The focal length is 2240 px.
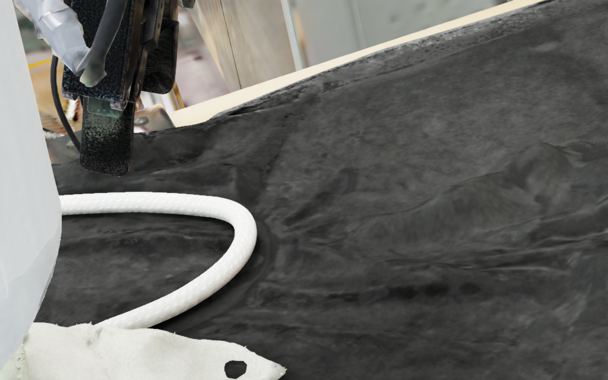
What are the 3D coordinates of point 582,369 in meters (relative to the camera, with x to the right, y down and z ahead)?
(0.134, 0.086, 1.076)

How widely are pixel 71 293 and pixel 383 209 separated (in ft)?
0.587

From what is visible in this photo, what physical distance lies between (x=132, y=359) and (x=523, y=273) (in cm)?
20.6

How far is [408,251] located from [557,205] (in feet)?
0.275

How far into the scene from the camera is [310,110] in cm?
136.1

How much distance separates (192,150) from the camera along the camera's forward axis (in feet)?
4.376

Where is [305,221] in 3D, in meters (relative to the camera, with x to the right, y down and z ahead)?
(0.001, 0.018, 1.248)

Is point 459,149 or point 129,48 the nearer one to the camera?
point 129,48

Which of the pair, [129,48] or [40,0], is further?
[129,48]

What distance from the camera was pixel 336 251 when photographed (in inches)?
47.64

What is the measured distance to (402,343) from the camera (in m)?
1.129

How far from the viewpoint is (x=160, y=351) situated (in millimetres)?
1130

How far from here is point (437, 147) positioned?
4.214ft

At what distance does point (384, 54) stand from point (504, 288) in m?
0.298

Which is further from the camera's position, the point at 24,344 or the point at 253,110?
the point at 253,110

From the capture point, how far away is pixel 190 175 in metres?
1.302

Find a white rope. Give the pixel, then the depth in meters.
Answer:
[212,285], 1.196 meters

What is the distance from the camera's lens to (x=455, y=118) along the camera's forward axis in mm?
1312
